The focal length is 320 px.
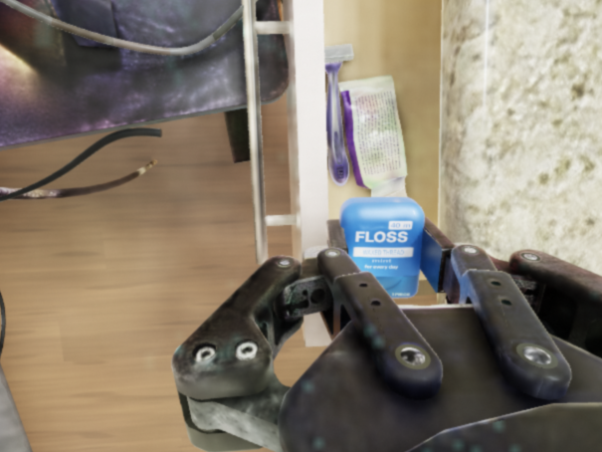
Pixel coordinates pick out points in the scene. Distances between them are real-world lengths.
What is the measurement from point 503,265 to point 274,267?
3.37 inches

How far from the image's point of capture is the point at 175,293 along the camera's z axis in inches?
40.44

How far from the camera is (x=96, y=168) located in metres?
0.94

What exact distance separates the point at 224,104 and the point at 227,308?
0.687 feet

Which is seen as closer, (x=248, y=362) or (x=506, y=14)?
(x=248, y=362)

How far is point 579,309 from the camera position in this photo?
0.10m

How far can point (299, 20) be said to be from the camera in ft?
0.61

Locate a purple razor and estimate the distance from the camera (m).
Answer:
(337, 51), 0.292 m

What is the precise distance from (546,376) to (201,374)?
2.79 inches

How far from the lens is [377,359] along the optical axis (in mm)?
74

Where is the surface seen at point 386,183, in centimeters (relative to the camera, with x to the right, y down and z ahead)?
(8.1, -4.1, 30.7)

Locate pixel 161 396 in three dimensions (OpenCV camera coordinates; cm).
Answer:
(-46.4, 56.4, 108.1)

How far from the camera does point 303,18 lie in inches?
7.38

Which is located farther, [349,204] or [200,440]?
[349,204]

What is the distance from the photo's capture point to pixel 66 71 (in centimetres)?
24.4

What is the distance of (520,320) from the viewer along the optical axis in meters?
0.08

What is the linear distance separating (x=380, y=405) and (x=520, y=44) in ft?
0.59

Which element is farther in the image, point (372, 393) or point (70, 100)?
point (70, 100)
